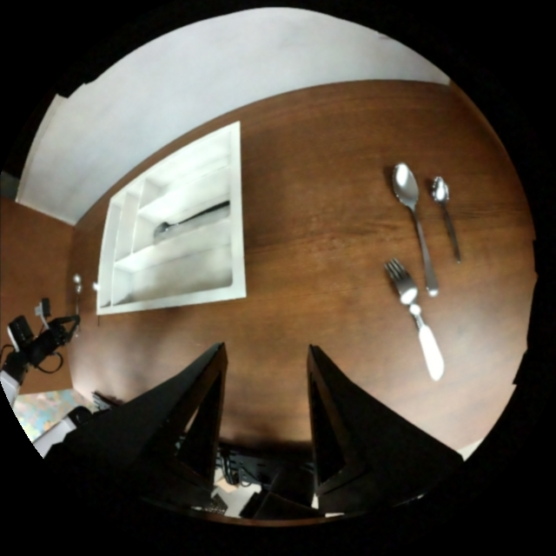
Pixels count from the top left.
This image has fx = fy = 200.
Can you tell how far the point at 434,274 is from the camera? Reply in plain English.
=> About 22.3 centimetres.
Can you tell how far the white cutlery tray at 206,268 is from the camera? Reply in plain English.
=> About 32.9 centimetres.
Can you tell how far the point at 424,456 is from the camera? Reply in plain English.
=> About 2.2 centimetres.
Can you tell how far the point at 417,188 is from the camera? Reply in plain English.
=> About 23.7 centimetres.
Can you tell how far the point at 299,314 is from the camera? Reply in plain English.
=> About 27.5 centimetres.
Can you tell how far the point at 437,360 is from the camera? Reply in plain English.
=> About 20.2 centimetres.
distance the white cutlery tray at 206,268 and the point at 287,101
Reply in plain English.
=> Estimated: 42.0 centimetres.
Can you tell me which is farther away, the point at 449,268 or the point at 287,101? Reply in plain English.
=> The point at 287,101 is the farther one.
